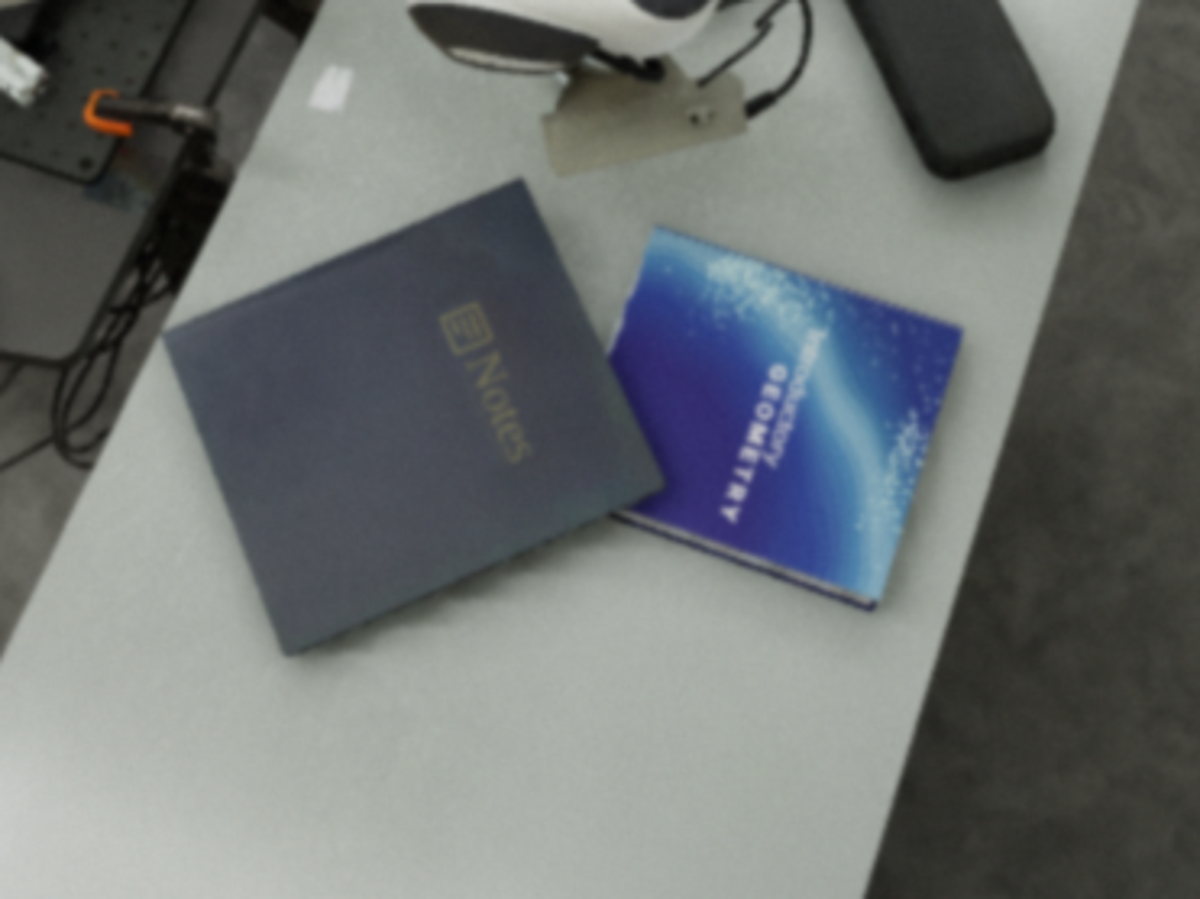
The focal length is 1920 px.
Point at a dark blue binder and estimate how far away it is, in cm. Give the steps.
Position in the image: (389, 476)
Edge pixels: (223, 496), (595, 330)
Span in the image = sqrt((595 - 223)^2 + (496 - 330)^2) = 407 px
True span ≈ 28.3 cm
Distance from the camera = focal length * true span / span in the image = 1920 * 28.3 / 407 = 133.5 cm
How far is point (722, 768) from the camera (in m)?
1.278
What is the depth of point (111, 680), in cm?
130.7
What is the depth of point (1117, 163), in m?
2.282
